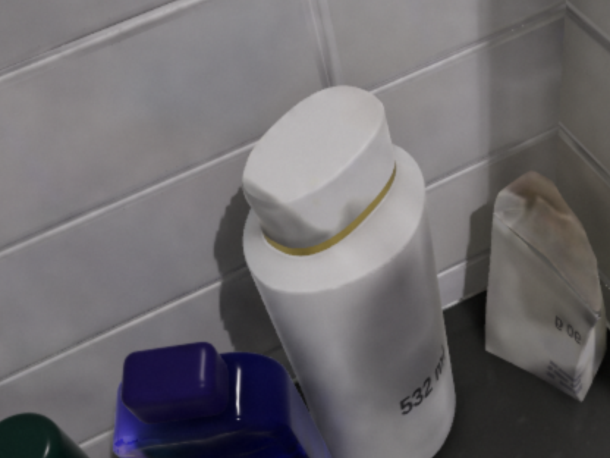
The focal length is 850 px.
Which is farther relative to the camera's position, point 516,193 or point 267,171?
point 516,193

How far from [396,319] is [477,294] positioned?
18.4 cm

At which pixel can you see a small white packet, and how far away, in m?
(566, 338), 0.422 m

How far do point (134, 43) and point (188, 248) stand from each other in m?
0.110

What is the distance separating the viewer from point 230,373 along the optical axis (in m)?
0.320

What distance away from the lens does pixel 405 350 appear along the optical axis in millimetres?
355

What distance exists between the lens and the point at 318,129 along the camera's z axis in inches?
12.04

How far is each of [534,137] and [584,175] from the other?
32 millimetres

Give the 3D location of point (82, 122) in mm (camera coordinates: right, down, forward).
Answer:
(-82, -39, 322)

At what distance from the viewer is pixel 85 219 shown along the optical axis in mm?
355

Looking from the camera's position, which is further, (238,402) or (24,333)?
(24,333)

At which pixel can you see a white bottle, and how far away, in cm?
(373, 285), 31.8 cm

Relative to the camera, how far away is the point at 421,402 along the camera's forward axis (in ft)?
1.293

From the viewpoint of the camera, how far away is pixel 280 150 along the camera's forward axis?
303mm

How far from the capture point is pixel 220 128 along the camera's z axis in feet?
1.145

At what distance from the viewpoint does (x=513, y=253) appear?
426 mm

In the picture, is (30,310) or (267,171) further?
(30,310)

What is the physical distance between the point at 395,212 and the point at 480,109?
0.107 metres

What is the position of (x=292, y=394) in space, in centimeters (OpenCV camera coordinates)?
(-0.5, 6.6, 34.0)
